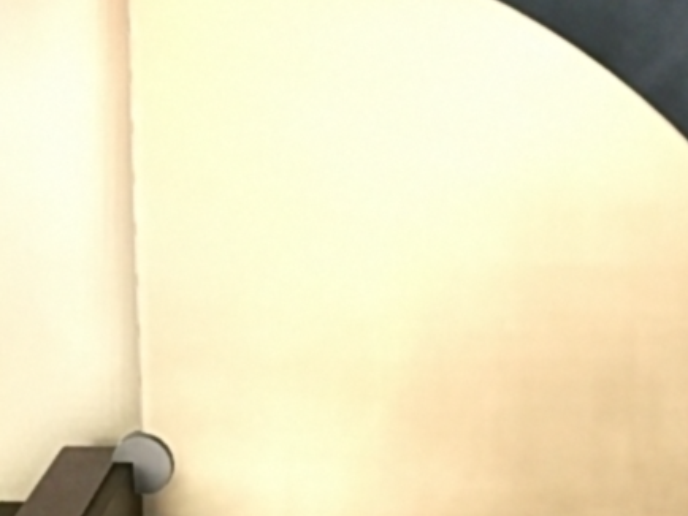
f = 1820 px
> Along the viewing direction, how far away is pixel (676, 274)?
Looks like 14.0 centimetres.
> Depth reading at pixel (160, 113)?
Maybe 14.3 centimetres.
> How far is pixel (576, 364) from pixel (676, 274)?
The distance is about 1.1 centimetres.
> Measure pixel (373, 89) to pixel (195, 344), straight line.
They're about 2.6 centimetres apart.
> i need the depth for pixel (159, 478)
Approximately 15.0 centimetres.
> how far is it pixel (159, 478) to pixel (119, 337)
About 1.3 centimetres apart.
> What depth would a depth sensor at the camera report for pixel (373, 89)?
The depth is 14.0 centimetres.
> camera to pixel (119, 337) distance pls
The depth is 15.5 centimetres.
